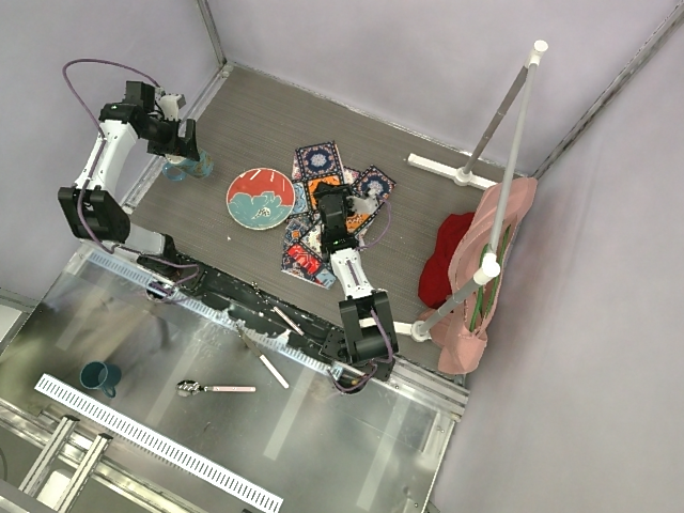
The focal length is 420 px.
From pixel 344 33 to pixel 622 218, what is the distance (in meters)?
0.905

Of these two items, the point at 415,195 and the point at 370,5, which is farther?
the point at 415,195

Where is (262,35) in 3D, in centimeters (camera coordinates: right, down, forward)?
(-26.1, -72.4, 137.5)

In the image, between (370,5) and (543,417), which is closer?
(543,417)

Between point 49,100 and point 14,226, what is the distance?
328 millimetres

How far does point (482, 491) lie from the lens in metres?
0.798

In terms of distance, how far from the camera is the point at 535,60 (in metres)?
0.853

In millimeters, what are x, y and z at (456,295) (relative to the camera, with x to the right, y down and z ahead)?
(229, 78, 835)

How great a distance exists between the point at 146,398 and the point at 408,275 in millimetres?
809

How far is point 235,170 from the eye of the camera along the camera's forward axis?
54.18 inches

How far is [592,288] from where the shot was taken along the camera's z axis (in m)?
0.707

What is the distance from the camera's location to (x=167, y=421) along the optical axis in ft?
3.661

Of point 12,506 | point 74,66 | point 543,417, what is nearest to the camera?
point 12,506

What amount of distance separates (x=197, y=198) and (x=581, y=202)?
1079mm

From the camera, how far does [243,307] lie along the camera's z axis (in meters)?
1.224

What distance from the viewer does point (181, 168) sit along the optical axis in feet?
3.813

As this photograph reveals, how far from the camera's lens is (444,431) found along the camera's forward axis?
110.7 centimetres
